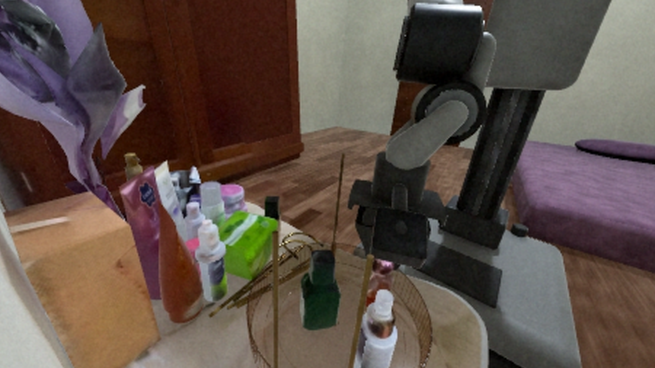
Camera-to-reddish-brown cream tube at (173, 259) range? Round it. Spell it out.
Twenty-nine centimetres

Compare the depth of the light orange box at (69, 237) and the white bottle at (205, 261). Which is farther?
The white bottle

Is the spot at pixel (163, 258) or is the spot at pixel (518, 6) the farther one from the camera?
The spot at pixel (518, 6)

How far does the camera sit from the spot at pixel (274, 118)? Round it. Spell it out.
One hundred fifty-seven centimetres

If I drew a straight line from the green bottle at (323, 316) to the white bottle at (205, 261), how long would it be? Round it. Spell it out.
Eighteen centimetres

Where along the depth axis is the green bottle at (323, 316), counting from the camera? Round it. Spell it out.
Thirty-two centimetres

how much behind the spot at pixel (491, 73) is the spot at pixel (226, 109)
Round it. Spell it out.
Seventy-four centimetres

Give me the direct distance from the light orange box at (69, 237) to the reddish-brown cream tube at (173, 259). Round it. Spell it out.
Ten centimetres

